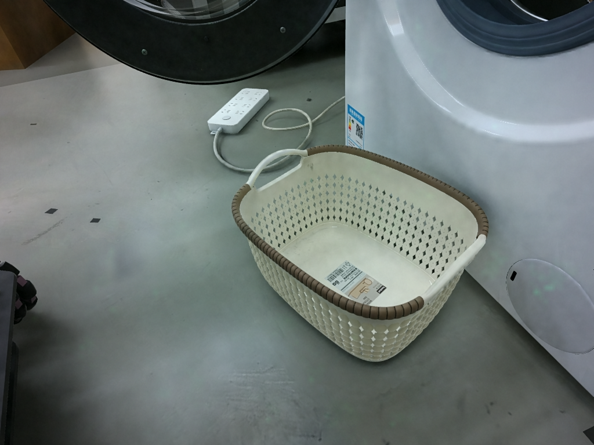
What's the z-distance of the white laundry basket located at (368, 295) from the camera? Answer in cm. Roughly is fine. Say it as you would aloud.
fifty-three centimetres

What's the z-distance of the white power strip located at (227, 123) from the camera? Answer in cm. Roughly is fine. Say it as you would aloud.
ninety-four centimetres

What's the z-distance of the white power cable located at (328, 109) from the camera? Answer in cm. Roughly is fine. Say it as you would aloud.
ninety-eight centimetres

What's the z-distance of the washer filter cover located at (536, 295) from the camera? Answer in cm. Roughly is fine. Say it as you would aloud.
forty-one centimetres

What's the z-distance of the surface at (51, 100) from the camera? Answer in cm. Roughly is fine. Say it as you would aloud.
one hundred twenty-three centimetres

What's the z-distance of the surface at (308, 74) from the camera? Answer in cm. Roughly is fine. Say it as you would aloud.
one hundred twenty-two centimetres

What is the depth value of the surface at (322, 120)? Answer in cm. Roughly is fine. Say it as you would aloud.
ninety-six centimetres

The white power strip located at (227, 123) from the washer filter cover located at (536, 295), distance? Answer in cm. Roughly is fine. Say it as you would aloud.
seventy-eight centimetres

